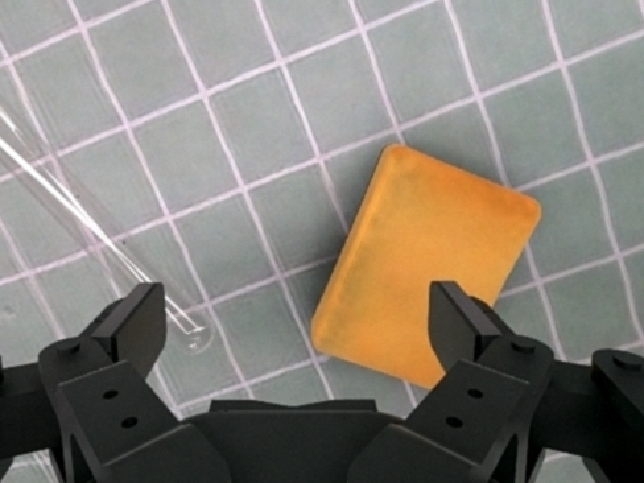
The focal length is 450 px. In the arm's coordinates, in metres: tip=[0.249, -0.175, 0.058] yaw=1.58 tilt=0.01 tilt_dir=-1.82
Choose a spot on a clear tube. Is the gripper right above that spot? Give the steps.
Clear tube: at (1, 128)
Spot straight below the gripper: (298, 241)
Offset right in the picture ≈ -0.126 m
Offset up in the picture ≈ 0.057 m
Picture right, in the arm's axes = (cos(yaw), sin(yaw)) = (cos(1.58), sin(1.58)) = (-0.009, 1.000)
Picture up, in the arm's axes = (-sin(yaw), cos(yaw)) = (-1.000, -0.009)
Move = offset right * picture right + offset up * picture up = -0.126 * (-0.009, 1.000) + 0.057 * (-1.000, -0.009) = (-0.056, -0.127) m
New position = tip + move = (0.249, -0.175) + (-0.056, -0.127) = (0.193, -0.302) m
Length of the move = sqrt((-0.056)^2 + (-0.127)^2) = 0.139 m
Lined up (within 0.02 m)? 0.139 >= 0.02, so no
